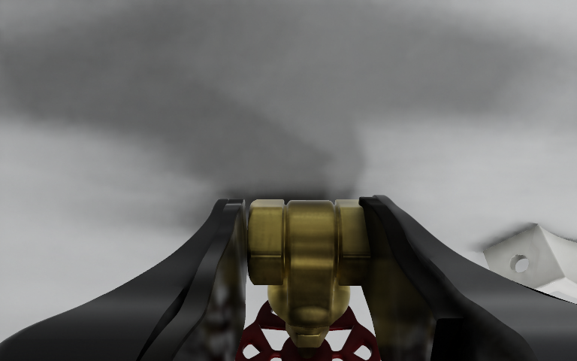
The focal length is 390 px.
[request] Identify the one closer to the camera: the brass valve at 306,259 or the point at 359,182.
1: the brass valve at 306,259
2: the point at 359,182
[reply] 1: the brass valve at 306,259
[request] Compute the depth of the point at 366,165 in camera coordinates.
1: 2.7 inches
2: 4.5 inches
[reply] 2: 4.5 inches
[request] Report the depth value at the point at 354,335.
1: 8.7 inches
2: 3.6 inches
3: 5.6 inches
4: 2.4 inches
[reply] 3: 5.6 inches
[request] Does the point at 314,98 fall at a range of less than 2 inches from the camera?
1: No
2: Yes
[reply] 1: No
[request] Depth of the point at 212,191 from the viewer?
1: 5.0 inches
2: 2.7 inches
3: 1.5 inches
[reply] 1: 5.0 inches
